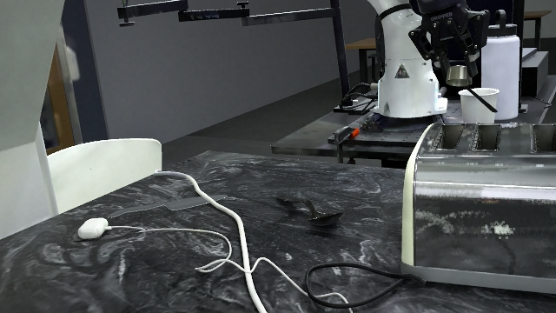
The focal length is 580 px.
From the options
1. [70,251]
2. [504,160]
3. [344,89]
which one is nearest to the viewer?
[504,160]

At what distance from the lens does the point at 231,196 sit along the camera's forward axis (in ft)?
3.898

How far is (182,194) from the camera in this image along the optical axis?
1.226m

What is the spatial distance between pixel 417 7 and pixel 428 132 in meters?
1.118

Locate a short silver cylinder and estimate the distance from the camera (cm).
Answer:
(457, 71), 99.1 cm

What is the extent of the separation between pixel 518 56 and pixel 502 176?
0.907 m

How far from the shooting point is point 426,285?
777mm

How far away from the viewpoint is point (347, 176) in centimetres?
124.3

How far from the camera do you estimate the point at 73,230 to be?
42.33 inches

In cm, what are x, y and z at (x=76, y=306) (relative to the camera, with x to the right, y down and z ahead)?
(-28.3, 21.0, 79.7)

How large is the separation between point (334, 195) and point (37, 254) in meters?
0.557

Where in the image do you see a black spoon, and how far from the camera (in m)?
[316,221], 0.974 m

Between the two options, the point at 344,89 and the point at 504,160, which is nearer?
the point at 504,160

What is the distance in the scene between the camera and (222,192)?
1.214 metres

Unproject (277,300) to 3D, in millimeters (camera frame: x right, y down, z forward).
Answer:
(-1, 192, 770)

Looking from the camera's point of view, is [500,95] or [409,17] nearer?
[409,17]

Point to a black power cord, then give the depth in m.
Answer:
(389, 289), 0.752 m

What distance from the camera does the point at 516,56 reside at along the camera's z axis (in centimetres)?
150.2

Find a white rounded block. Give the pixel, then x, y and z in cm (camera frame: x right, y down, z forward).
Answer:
[96, 225], at (-32.7, 12.5, 103.2)

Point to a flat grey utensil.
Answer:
(196,203)

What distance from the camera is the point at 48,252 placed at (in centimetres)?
98.7

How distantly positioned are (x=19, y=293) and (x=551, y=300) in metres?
0.732
